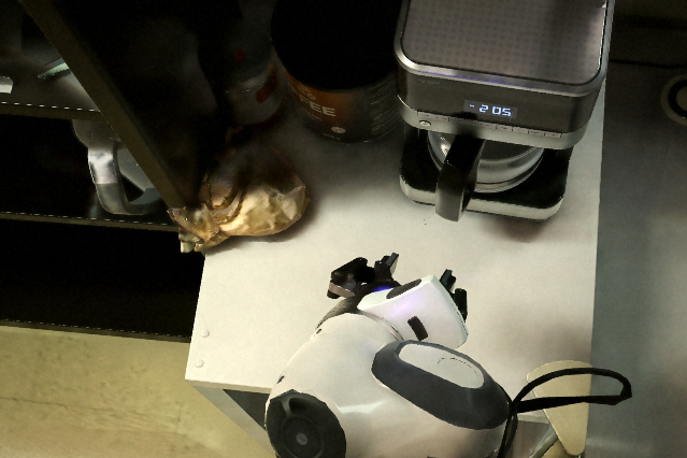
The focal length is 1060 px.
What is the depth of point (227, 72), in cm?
123.8
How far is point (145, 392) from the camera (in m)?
2.12
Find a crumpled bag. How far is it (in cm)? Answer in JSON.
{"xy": [237, 188], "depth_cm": 128.5}
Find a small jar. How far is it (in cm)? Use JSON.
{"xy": [272, 108], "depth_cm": 132.9}
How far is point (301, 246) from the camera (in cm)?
131.9
